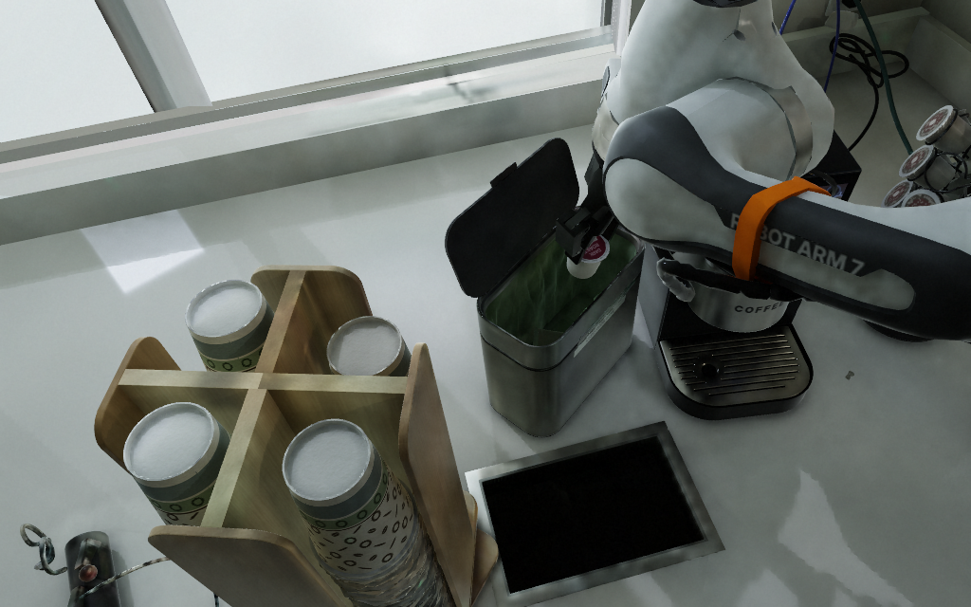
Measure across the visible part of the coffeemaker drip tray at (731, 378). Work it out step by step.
Actual size: about 21.0 cm
Edge pixels: (663, 383), (812, 365)
Apparent size = sqrt((812 - 663)^2 + (383 - 365)^2) = 150 px
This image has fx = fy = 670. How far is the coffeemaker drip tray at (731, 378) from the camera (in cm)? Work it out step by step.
Distance = focal length * actual size / apparent size = 670 * 21.0 / 150 = 93.8 cm
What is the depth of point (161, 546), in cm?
42.9
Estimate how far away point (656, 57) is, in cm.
50.1
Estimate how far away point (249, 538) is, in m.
0.404
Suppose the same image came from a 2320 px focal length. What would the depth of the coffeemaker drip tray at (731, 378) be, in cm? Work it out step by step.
Distance = focal length * actual size / apparent size = 2320 * 21.0 / 150 = 324.8 cm
